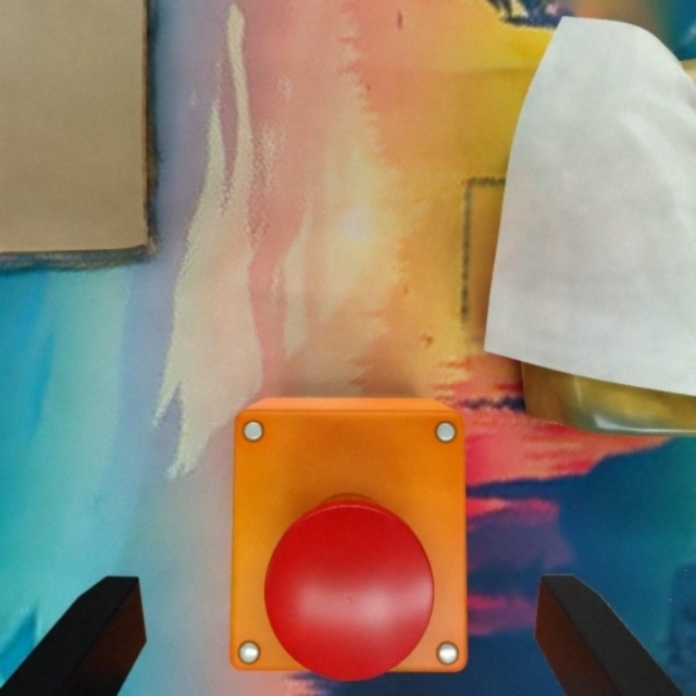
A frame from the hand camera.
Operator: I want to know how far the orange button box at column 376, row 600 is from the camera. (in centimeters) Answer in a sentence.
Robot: Measured from the camera, the orange button box at column 376, row 600 is 7.3 centimeters away.
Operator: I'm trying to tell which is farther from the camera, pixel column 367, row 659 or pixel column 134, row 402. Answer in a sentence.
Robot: Of pixel column 367, row 659 and pixel column 134, row 402, the one farther from the camera is pixel column 134, row 402.
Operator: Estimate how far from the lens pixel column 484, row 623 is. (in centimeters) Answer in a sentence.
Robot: Seen from the camera, pixel column 484, row 623 lies at a depth of 15.6 centimeters.
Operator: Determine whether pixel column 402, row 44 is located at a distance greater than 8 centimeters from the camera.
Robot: yes
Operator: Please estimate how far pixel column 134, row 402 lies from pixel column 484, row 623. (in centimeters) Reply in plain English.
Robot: Straight-line distance, pixel column 134, row 402 to pixel column 484, row 623: 20.1 centimeters.
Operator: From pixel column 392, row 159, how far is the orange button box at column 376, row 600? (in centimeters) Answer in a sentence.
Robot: From pixel column 392, row 159 to the orange button box at column 376, row 600 it is 18.1 centimeters.
